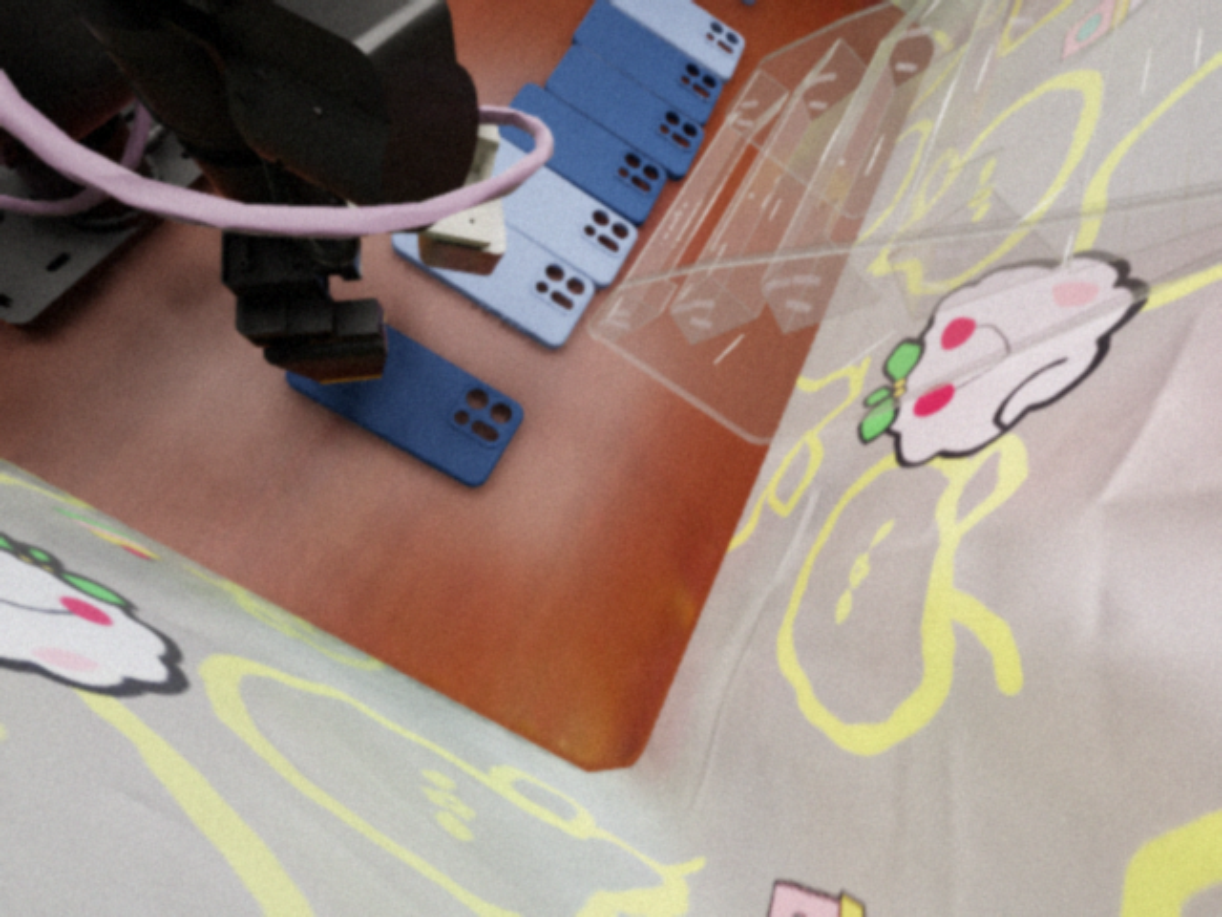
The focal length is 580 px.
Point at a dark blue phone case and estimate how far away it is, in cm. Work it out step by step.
Pixel: (602, 90)
Edges: (559, 63), (692, 158)
Size in pixels = sqrt((692 - 559)**2 + (158 - 63)**2) = 163 px
Actual size ~ 14.8 cm
Distance = focal length * actual size / size in pixels = 580 * 14.8 / 163 = 52.7 cm
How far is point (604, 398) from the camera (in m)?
0.46
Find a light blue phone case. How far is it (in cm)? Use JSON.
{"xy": [524, 304], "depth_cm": 45.0}
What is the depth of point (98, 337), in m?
0.36
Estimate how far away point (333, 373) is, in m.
0.32
